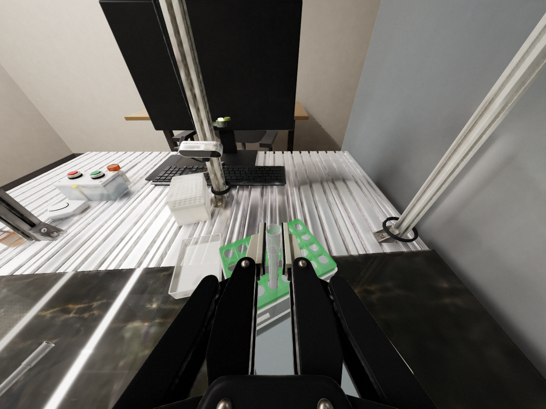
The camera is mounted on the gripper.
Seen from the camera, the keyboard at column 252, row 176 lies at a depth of 0.560 meters.
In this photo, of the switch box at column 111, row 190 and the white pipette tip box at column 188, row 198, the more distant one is the switch box.
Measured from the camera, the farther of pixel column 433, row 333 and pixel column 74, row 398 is pixel column 433, row 333.
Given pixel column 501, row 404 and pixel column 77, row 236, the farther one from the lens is pixel column 77, row 236.
